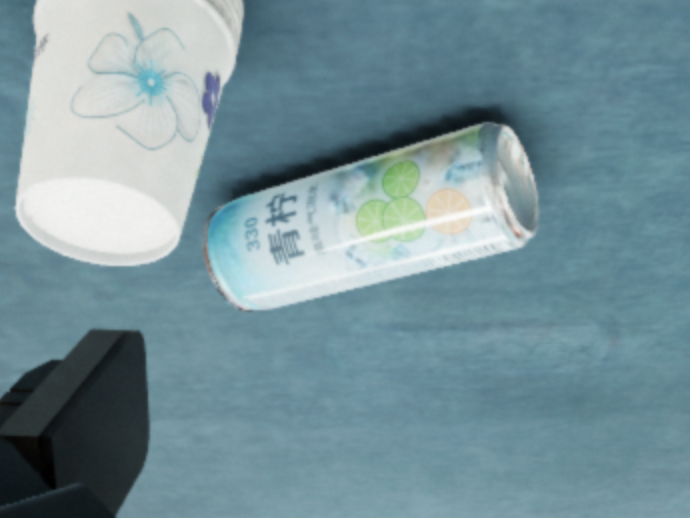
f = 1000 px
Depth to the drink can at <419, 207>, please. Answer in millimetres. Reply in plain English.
It's 414 millimetres away.
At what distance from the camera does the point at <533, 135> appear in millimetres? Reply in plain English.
About 440 millimetres.
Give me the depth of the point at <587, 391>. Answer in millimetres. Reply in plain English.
Around 673 millimetres.
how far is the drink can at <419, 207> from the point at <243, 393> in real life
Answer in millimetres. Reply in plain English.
About 325 millimetres, straight-line.
